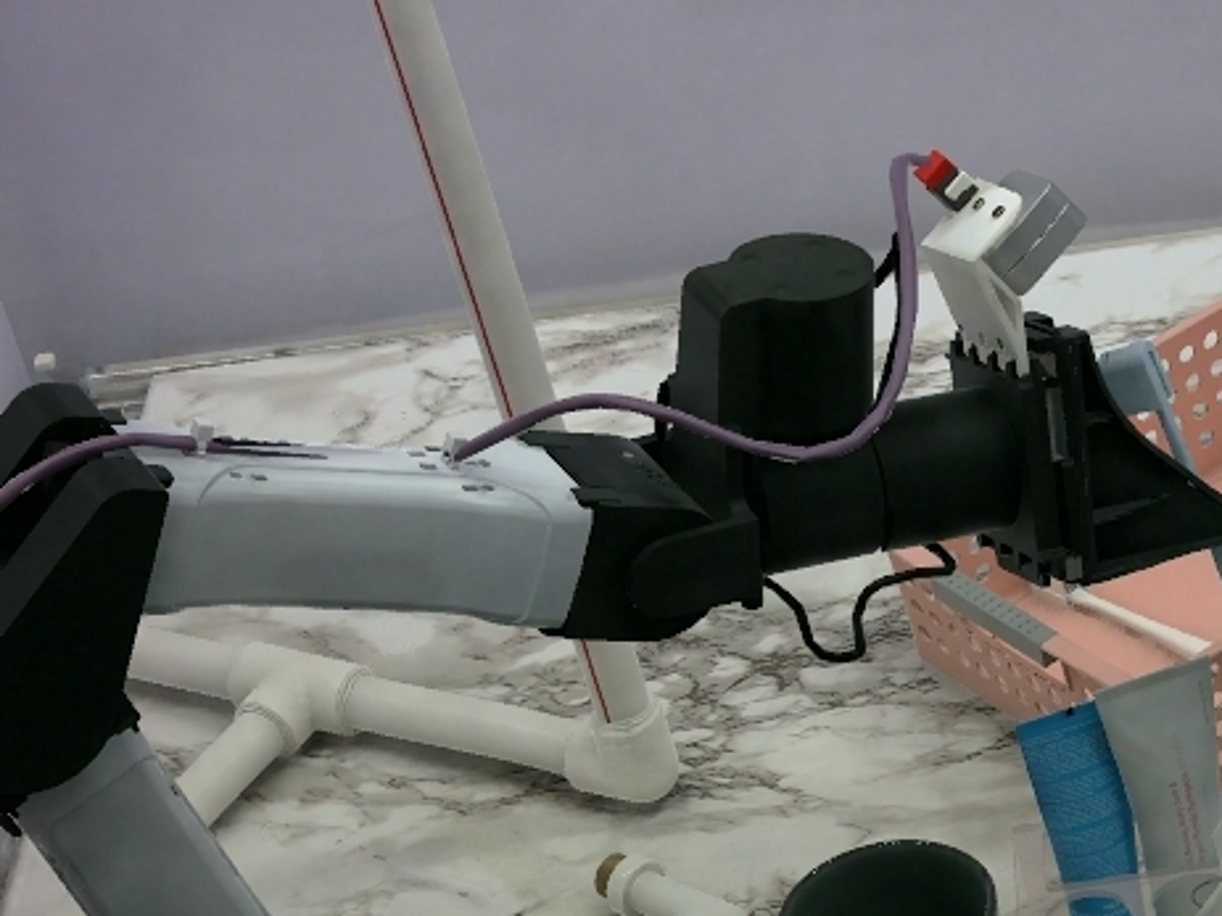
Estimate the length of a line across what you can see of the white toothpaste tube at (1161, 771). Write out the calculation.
True size ≈ 4.1 cm
Opposite edges: (1124, 783), (1219, 754)
Size in pixels = √((1219 - 1124)² + (783 - 754)²) = 99 px
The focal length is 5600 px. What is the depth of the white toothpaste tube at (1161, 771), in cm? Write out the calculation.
Distance = focal length · true size / size in pixels = 5600 · 4.1 / 99 = 231.9 cm
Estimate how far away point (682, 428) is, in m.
2.140
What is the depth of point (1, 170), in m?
2.893
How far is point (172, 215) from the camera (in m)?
2.896
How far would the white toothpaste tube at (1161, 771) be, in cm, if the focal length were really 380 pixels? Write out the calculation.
Distance = focal length · true size / size in pixels = 380 · 4.1 / 99 = 15.7 cm
